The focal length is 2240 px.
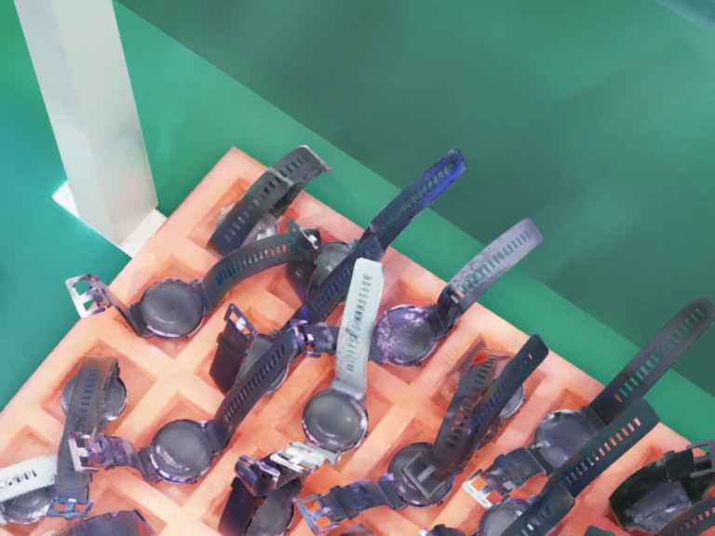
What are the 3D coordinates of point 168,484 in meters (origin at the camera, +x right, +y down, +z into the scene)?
(-0.125, 0.144, 1.492)

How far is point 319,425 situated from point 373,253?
123 mm

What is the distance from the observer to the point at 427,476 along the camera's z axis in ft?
4.803

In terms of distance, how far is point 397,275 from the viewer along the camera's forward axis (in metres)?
1.540

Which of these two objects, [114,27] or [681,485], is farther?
[681,485]

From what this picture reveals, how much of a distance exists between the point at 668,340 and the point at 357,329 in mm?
205

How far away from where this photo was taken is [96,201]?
5.039ft

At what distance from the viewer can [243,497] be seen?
142.7 centimetres

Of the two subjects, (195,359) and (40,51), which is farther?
(195,359)

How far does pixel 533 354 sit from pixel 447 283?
133 mm

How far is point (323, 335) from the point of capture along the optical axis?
148.1 cm

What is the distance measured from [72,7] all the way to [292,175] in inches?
10.48

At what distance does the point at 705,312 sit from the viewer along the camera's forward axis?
147.3 centimetres

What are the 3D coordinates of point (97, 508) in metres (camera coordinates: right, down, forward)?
(-0.172, 0.160, 1.486)

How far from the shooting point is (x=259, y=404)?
4.974 feet

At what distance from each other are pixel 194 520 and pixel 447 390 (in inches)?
7.63

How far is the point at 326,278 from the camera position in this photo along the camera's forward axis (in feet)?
4.892

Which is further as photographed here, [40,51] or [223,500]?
[223,500]

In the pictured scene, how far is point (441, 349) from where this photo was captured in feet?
4.968

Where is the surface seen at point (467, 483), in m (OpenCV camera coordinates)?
(0.070, 0.138, 1.432)

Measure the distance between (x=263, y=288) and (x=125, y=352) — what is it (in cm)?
10.4
